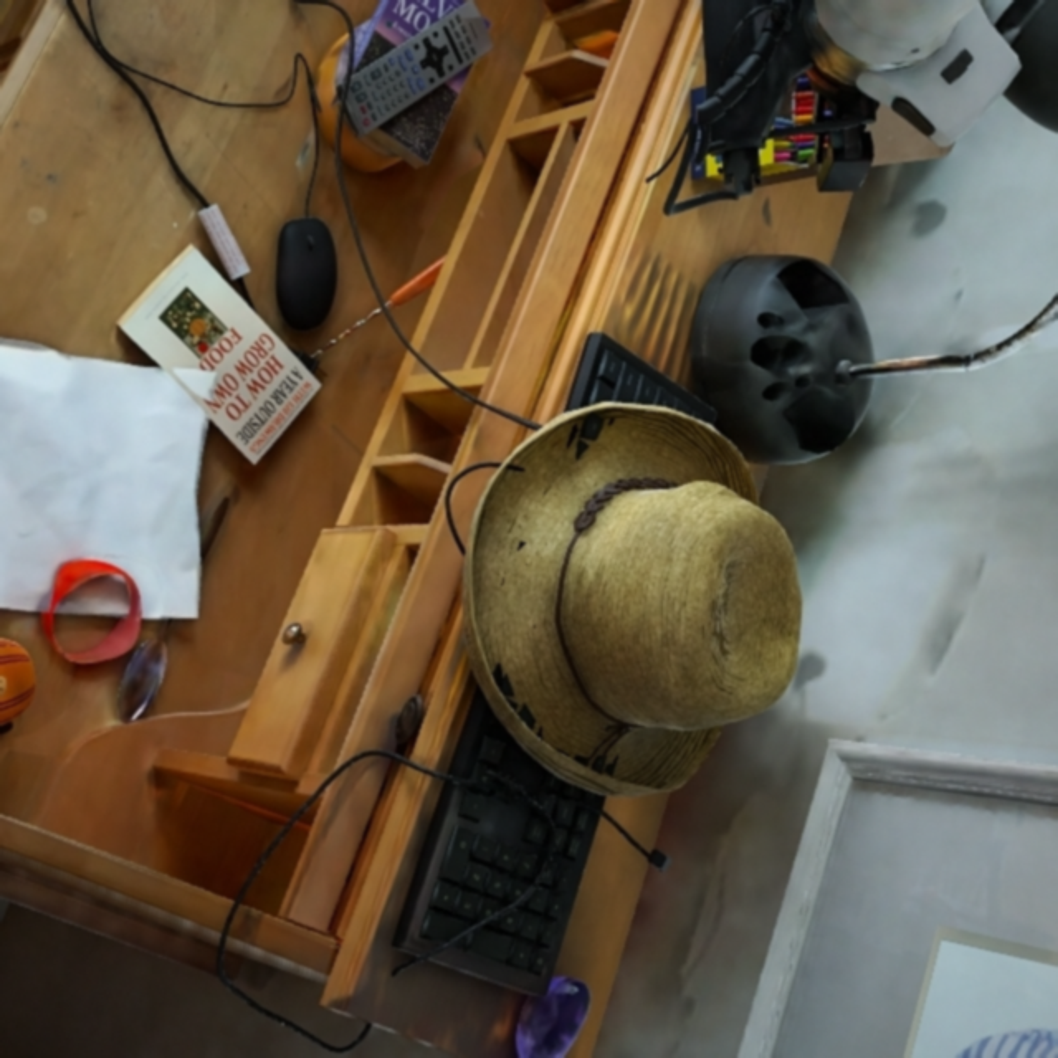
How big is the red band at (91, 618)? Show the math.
Actual span ≈ 8.6 cm
Opposite edges: (91, 560), (91, 662)
Span in pixels = 662 − 560 = 102 px
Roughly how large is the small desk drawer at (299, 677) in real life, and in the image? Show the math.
Actual span ≈ 21.0 cm
Opposite edges: (261, 774), (360, 527)
Span in pixels = √((360 − 261)² + (774 − 527)²) = 266 px
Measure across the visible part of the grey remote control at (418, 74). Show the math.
Actual span ≈ 4.8 cm
Opposite edges: (400, 46), (429, 90)
Span in pixels = √((429 − 400)² + (90 − 46)²) = 53 px
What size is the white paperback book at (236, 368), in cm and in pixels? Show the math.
Actual span ≈ 17.6 cm
Opposite edges: (152, 281), (289, 423)
Span in pixels = √((289 − 152)² + (423 − 281)²) = 197 px
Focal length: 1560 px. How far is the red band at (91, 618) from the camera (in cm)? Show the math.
Distance = focal length × actual span ÷ span in pixels = 1560 × 8.6 ÷ 102 = 131.5 cm
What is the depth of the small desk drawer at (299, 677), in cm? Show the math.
Distance = focal length × actual span ÷ span in pixels = 1560 × 21.0 ÷ 266 = 123.2 cm
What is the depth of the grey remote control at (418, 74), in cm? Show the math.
Distance = focal length × actual span ÷ span in pixels = 1560 × 4.8 ÷ 53 = 141.3 cm
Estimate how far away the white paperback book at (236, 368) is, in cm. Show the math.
Distance = focal length × actual span ÷ span in pixels = 1560 × 17.6 ÷ 197 = 139.4 cm
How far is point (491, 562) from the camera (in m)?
1.052
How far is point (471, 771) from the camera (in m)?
1.029
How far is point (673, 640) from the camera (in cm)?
99.9
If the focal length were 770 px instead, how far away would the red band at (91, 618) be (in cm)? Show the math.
Distance = focal length × actual span ÷ span in pixels = 770 × 8.6 ÷ 102 = 64.9 cm
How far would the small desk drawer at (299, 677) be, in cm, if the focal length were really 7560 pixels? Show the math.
Distance = focal length × actual span ÷ span in pixels = 7560 × 21.0 ÷ 266 = 596.8 cm
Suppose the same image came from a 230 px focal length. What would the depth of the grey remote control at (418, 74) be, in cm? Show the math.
Distance = focal length × actual span ÷ span in pixels = 230 × 4.8 ÷ 53 = 20.8 cm
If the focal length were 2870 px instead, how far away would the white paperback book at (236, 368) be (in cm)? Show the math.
Distance = focal length × actual span ÷ span in pixels = 2870 × 17.6 ÷ 197 = 256.4 cm
